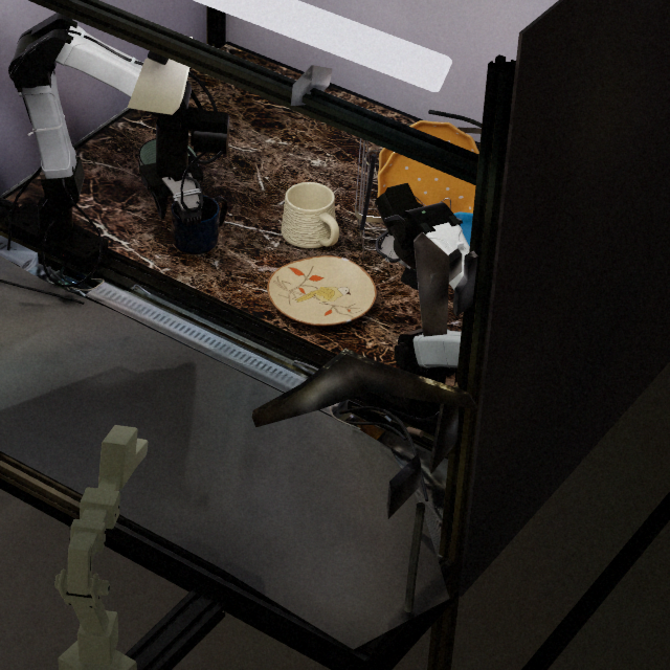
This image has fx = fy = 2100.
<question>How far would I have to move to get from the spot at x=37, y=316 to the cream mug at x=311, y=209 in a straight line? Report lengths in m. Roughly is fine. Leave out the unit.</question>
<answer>0.5</answer>
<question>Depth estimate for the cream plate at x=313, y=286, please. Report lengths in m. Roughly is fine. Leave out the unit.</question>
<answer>3.8</answer>
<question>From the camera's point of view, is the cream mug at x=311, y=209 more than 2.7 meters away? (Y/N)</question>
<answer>Y</answer>
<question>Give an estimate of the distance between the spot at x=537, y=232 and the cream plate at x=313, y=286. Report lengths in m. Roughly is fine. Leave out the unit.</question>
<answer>0.9</answer>
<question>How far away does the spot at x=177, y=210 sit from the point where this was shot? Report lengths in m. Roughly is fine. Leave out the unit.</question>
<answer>3.8</answer>
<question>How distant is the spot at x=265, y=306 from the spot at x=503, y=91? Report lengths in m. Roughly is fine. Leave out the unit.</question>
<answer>1.1</answer>
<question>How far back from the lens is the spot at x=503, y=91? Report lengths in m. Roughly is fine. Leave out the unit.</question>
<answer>2.7</answer>
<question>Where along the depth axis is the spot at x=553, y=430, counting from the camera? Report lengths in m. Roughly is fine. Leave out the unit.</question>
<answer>3.4</answer>
